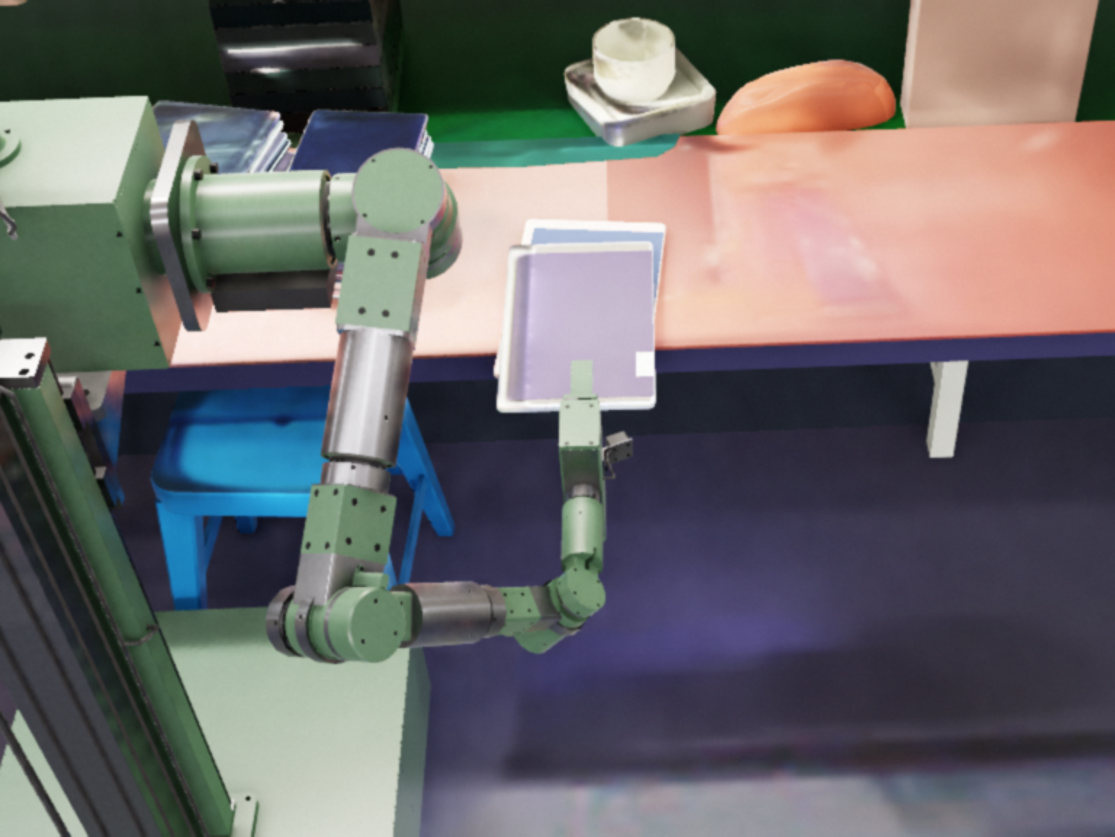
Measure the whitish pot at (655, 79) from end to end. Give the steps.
True size ≈ 17.8 cm
Edge pixels: (595, 32), (670, 133)
Size in pixels = √((670 - 595)² + (133 - 32)²) = 126 px
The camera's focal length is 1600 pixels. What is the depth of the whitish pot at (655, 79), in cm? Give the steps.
Depth = focal length × true size / size in pixels = 1600 × 17.8 / 126 = 226.0 cm
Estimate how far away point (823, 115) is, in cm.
224.3
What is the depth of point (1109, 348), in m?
1.99
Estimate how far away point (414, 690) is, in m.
2.19
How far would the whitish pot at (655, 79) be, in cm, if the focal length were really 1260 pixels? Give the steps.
Depth = focal length × true size / size in pixels = 1260 × 17.8 / 126 = 178.0 cm
